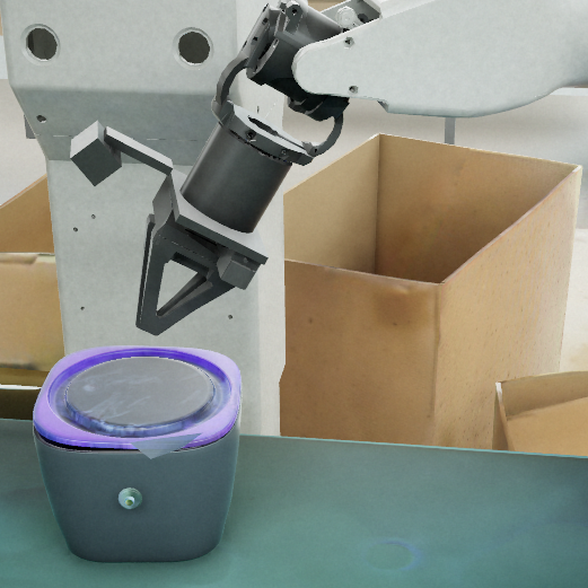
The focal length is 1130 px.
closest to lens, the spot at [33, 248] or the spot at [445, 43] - the spot at [445, 43]
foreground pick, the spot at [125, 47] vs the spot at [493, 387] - the spot at [125, 47]
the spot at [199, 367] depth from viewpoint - 85.0 cm
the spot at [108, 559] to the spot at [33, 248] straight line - 157.4 cm
